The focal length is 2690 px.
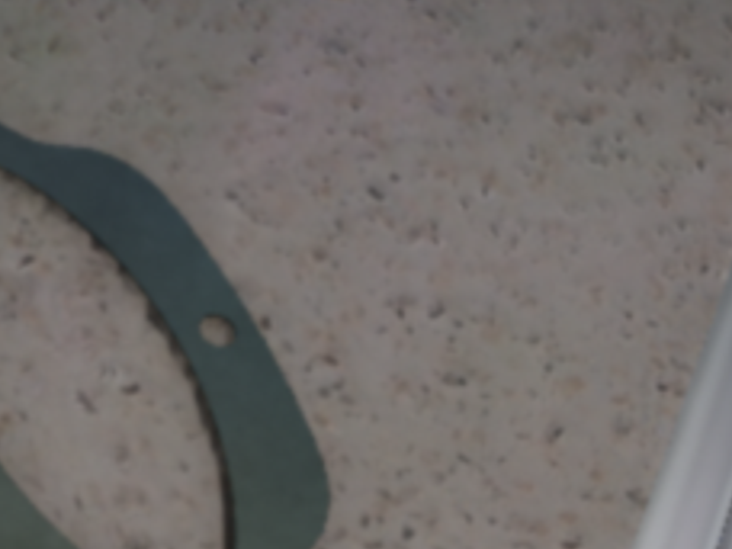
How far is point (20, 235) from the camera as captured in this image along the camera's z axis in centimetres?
56.7

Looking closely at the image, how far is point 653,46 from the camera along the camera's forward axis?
658 millimetres

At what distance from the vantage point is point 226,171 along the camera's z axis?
1.952 feet

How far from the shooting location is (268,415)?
558 mm

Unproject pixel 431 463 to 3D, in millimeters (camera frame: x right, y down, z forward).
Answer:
(14, 39, 568)

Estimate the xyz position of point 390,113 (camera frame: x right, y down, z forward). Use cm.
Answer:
(0.6, -3.7, 62.0)

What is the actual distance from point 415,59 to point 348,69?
18 mm

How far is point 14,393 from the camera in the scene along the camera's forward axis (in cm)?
54.5

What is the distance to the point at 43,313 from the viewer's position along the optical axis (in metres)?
0.558

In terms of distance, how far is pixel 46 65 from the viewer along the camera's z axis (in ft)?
1.954

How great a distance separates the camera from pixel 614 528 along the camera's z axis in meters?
0.574

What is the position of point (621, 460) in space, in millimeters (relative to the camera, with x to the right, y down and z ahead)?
(54, 40, 584)

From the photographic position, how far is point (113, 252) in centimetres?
56.9
